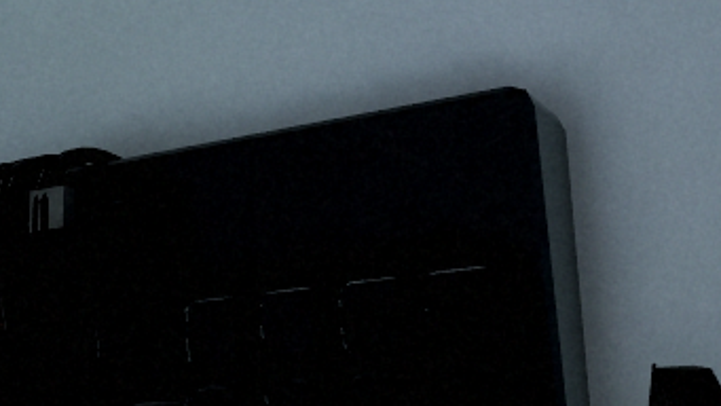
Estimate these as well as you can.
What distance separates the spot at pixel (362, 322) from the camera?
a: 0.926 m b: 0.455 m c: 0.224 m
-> c
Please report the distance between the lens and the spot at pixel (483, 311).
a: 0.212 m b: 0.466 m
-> a
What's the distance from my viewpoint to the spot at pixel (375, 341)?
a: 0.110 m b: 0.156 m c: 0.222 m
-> c
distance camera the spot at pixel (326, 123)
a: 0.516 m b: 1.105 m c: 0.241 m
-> c
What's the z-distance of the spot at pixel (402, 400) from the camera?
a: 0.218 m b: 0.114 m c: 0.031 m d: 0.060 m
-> a
